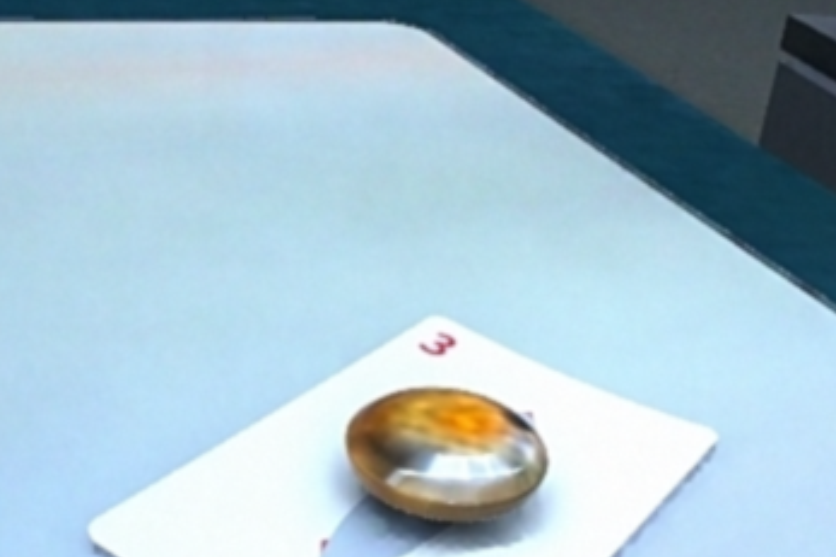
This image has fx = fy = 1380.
Q: How wide should I open the fingers to get around the glossy amber-brown disc? Measure in centimeters. A rough figure will do.
A: 3
Q: How far off is the playing card from whoever took this picture? Measure in centimeters. A rough figure will do.
A: 19
